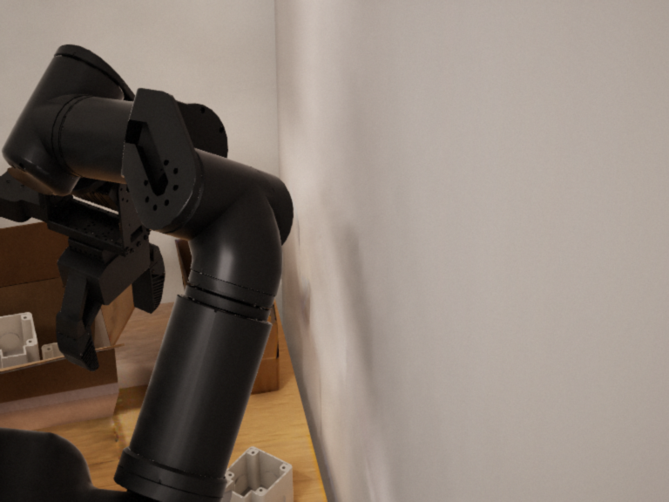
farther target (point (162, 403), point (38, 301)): Point (38, 301)
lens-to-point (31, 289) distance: 2.6 m
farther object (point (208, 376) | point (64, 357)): Point (64, 357)
